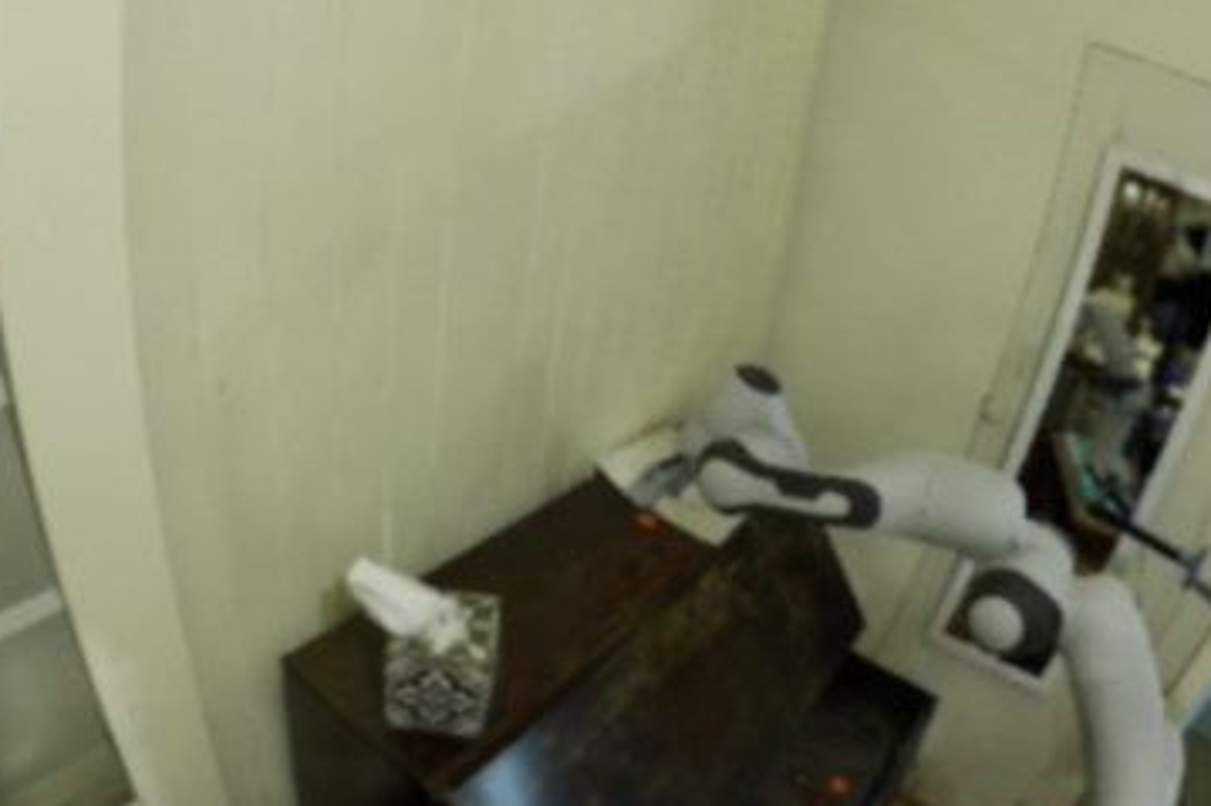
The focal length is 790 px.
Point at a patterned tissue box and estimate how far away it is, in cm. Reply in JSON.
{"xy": [416, 693], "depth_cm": 81.5}
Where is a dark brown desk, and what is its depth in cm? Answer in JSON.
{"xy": [595, 804], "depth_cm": 90.5}
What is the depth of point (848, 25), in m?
1.50
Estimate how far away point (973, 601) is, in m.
0.77
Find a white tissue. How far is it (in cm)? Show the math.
Pixel: (376, 581)
Opposite edges: (347, 578), (428, 618)
Size in the image = sqrt((428 - 347)^2 + (618 - 578)^2) = 90 px
Physical size: about 9.6 cm
Depth = focal length * physical size / size in the image = 790 * 9.6 / 90 = 84.3 cm
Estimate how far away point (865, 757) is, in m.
1.33
